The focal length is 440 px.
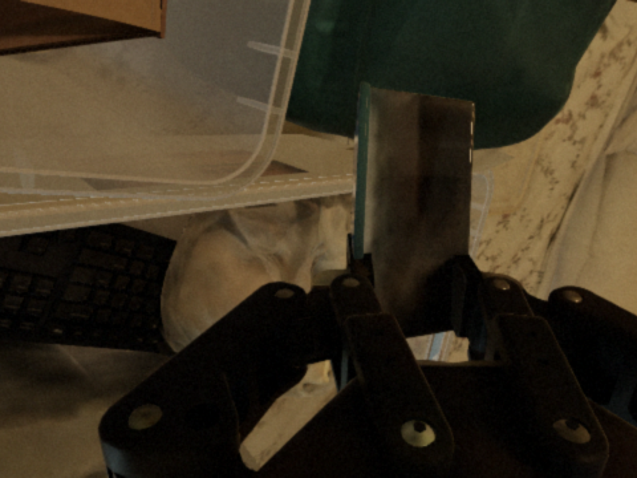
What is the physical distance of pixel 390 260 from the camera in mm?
146

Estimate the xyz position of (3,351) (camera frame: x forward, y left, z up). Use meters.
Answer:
(0.420, 0.281, -0.101)

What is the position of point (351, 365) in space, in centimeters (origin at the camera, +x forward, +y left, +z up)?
(10.1, -0.8, -2.9)

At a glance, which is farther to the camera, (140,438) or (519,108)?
(519,108)

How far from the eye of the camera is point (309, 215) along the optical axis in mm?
469

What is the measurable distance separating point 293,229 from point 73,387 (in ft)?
0.810

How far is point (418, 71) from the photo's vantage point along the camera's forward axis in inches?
10.02

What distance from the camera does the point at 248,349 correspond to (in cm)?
10.1

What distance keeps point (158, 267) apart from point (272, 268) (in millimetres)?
127

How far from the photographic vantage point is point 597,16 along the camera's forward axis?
7.86 inches

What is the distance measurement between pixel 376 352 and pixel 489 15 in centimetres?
21.4

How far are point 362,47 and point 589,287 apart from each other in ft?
3.735

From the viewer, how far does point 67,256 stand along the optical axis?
0.445 meters

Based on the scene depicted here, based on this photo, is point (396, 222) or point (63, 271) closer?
point (396, 222)

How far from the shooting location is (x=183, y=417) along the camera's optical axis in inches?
3.12

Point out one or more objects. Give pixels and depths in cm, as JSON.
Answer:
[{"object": "dark rectangular slab", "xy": [425, 130], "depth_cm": 14.2}]

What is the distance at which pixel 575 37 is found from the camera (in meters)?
0.208

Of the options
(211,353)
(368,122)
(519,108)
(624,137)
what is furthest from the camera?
(624,137)
